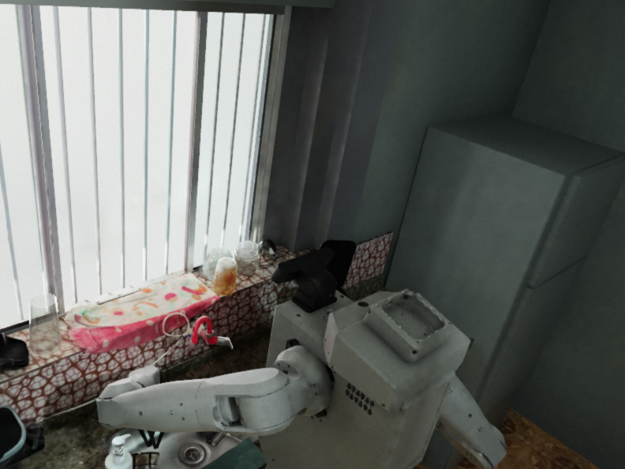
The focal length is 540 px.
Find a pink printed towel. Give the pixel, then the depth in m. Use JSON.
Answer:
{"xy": [144, 322], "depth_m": 1.811}

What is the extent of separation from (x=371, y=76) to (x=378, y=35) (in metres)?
0.15

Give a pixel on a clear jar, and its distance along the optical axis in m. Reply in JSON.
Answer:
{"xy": [248, 252], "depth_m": 2.103}

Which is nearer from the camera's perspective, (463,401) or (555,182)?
(463,401)

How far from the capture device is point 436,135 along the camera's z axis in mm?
2464

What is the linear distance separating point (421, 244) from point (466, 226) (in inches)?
10.38

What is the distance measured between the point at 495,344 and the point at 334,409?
5.004 ft

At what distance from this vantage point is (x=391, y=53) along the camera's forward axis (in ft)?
6.97

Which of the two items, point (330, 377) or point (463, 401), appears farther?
point (463, 401)

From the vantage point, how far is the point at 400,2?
6.679 ft

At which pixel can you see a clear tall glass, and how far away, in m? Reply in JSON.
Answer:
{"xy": [43, 315], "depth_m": 1.538}

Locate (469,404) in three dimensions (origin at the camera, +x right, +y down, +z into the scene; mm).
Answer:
(403, 439, 1414)

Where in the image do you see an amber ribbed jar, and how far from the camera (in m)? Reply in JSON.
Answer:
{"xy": [221, 287], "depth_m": 2.003}

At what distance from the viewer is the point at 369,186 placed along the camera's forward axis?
2.42 m

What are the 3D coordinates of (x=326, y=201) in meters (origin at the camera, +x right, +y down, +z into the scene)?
(0.057, -0.139, 2.316)

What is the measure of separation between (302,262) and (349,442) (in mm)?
410

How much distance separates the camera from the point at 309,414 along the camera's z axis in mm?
1194

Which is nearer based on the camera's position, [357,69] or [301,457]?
[301,457]

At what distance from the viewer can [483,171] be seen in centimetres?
234.3

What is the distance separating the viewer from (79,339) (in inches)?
66.03

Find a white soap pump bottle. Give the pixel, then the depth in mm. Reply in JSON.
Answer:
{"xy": [121, 457], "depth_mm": 1440}

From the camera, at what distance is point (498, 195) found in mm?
2319
